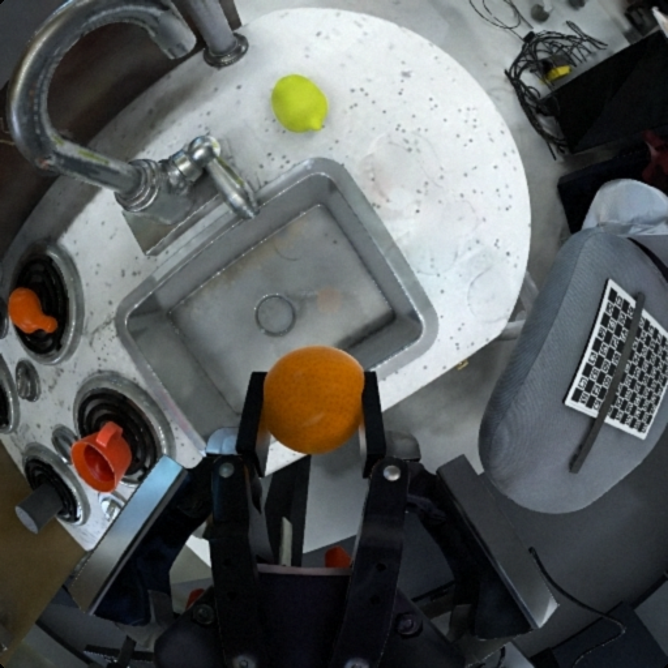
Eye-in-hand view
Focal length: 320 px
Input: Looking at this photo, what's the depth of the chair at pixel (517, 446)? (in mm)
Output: I'd estimate 402 mm.
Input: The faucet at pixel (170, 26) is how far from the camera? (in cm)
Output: 8.6 cm or so.
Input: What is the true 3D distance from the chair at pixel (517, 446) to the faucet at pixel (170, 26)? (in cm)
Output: Best guess: 55.9 cm.
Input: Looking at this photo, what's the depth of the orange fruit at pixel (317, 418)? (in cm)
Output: 10.3 cm, roughly.
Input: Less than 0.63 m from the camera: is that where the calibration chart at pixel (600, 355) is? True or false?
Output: true
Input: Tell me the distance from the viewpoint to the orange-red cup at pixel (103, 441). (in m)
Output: The depth is 0.224 m.
